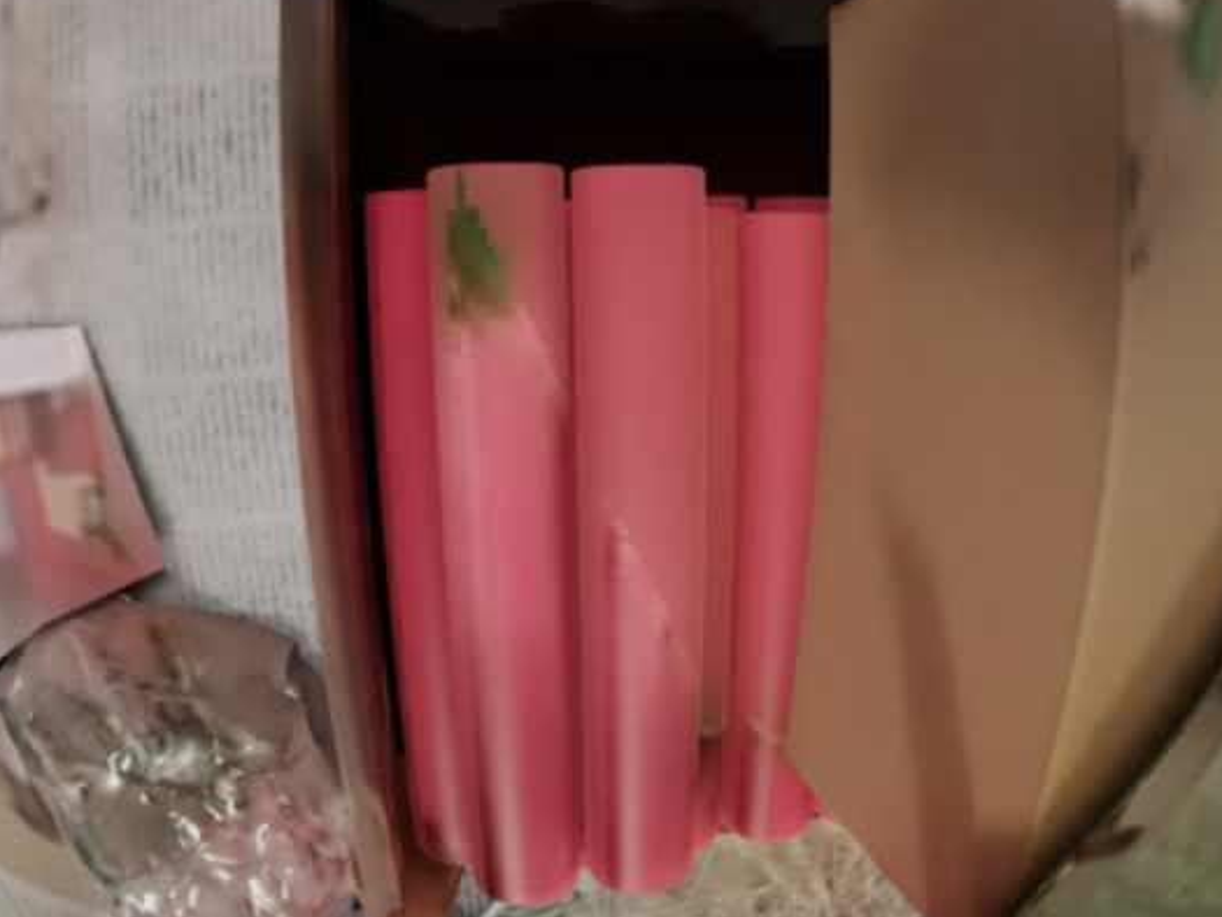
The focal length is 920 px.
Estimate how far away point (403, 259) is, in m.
0.242
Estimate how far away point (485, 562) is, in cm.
23.2
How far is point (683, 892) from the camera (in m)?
0.377
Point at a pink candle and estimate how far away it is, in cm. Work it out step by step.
Position in the image: (527, 422)
Opposite edges: (444, 536), (572, 532)
Apparent size = sqrt((572 - 444)^2 + (536 - 532)^2) = 128 px
True size ≈ 3.4 cm
Distance from the camera = focal length * true size / apparent size = 920 * 3.4 / 128 = 24.4 cm
